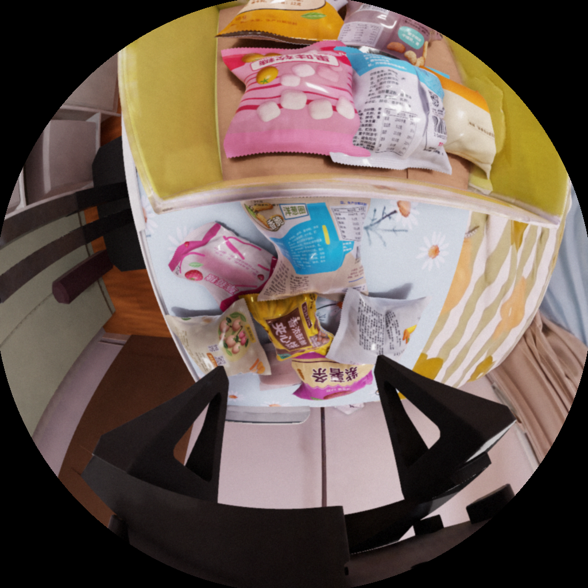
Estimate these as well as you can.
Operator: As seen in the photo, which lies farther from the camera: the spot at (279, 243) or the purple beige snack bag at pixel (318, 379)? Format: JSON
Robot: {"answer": "purple beige snack bag at pixel (318, 379)"}
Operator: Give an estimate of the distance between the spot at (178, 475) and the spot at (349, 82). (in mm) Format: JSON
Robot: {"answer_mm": 237}
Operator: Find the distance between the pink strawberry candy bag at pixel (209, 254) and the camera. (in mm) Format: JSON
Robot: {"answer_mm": 181}
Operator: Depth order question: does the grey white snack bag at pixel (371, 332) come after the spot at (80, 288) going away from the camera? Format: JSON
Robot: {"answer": false}
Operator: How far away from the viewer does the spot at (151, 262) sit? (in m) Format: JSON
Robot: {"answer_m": 0.21}
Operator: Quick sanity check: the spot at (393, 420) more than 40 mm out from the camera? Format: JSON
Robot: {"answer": true}
